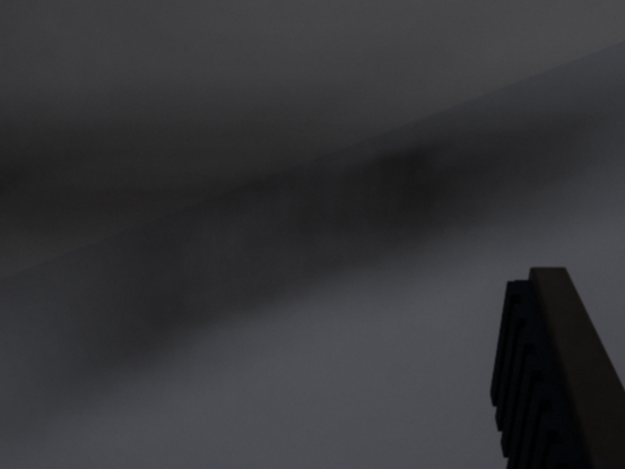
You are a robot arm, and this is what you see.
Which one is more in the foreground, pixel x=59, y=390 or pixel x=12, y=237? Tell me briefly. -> Depth-wise, of pixel x=59, y=390 and pixel x=12, y=237, the nearer is pixel x=12, y=237.
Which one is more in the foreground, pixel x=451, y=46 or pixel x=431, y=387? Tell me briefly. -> Depth-wise, of pixel x=451, y=46 and pixel x=431, y=387, the nearer is pixel x=451, y=46.
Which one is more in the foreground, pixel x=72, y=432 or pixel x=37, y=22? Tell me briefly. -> Depth-wise, of pixel x=72, y=432 and pixel x=37, y=22, the nearer is pixel x=37, y=22.
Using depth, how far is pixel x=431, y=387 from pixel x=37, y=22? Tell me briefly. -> The distance from pixel x=431, y=387 to pixel x=37, y=22 is 11.5cm.
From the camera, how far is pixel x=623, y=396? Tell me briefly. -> The distance between the lens and pixel x=623, y=396 is 9.7cm.
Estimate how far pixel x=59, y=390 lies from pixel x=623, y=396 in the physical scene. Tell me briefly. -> The real-world distance between pixel x=623, y=396 and pixel x=59, y=390 is approximately 12.8cm.
